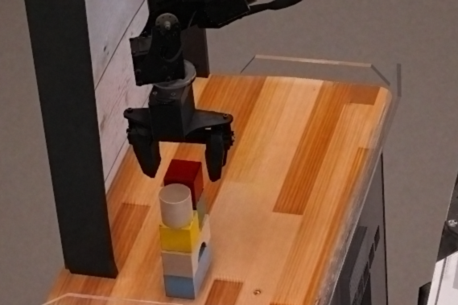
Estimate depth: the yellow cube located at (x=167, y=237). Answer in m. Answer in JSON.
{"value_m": 2.09}
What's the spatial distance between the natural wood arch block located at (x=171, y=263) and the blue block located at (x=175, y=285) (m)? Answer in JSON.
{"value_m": 0.03}
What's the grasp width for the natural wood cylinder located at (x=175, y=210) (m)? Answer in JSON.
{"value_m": 0.03}
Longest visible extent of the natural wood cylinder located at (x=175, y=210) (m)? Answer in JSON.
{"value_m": 0.04}
